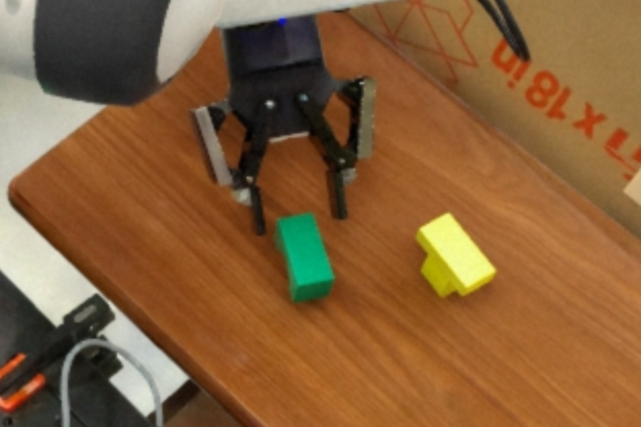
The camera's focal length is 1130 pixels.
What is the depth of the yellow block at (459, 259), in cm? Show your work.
True span: about 6.3 cm
Edges: (429, 221), (480, 285)
Span in pixels = sqrt((480 - 429)^2 + (285 - 221)^2) = 82 px
Depth = focal length * true span / span in pixels = 1130 * 6.3 / 82 = 86.8 cm
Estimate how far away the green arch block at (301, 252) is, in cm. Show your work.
True span: about 6.6 cm
Edges: (290, 217), (316, 297)
Span in pixels = sqrt((316 - 290)^2 + (297 - 217)^2) = 84 px
Depth = focal length * true span / span in pixels = 1130 * 6.6 / 84 = 88.8 cm
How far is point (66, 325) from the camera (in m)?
0.805
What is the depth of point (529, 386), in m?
0.867
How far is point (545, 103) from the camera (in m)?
0.967
